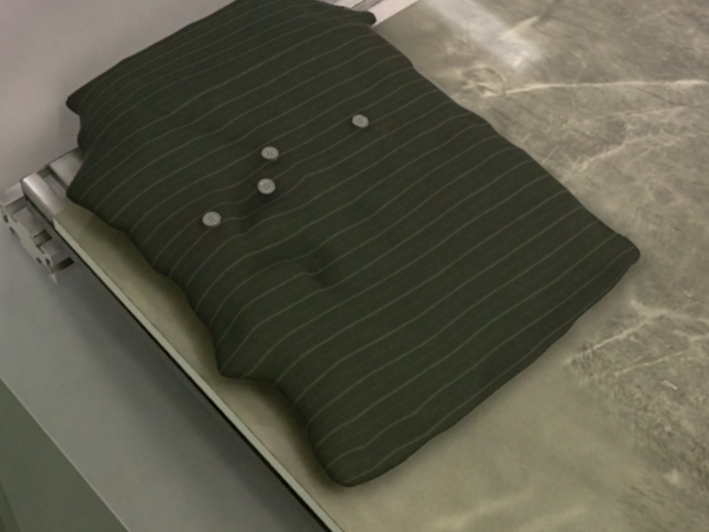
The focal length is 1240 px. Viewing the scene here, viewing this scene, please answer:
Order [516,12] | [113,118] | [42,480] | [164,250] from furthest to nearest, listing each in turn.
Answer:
[42,480] > [516,12] > [113,118] > [164,250]

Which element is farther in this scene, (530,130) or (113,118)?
(530,130)

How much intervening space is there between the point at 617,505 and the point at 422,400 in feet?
0.342

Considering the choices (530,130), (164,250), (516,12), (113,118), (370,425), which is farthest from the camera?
(516,12)

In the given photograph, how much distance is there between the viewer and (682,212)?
0.702m

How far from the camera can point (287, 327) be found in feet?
1.969

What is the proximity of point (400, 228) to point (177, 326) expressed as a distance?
0.418ft

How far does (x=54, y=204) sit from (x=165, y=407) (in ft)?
0.432

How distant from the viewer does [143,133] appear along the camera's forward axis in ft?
2.178

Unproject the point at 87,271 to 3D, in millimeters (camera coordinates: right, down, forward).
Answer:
(-152, 3, 699)

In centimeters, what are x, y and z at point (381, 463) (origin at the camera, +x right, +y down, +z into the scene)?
(1.2, 9.3, 58.6)

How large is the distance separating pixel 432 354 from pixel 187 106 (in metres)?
0.196

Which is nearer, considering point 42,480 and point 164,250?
point 164,250

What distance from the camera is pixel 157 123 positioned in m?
0.670

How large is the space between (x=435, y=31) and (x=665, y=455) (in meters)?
0.308

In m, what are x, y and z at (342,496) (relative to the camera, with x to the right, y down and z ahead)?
(-0.006, 0.109, 0.589)

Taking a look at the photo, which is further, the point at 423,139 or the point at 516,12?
the point at 516,12

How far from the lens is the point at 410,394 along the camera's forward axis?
1.979 feet

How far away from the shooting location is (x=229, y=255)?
2.039 ft

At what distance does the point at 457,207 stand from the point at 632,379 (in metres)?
0.127

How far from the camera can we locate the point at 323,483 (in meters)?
0.593

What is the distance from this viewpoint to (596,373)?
637mm

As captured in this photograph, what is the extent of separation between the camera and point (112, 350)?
0.718 meters
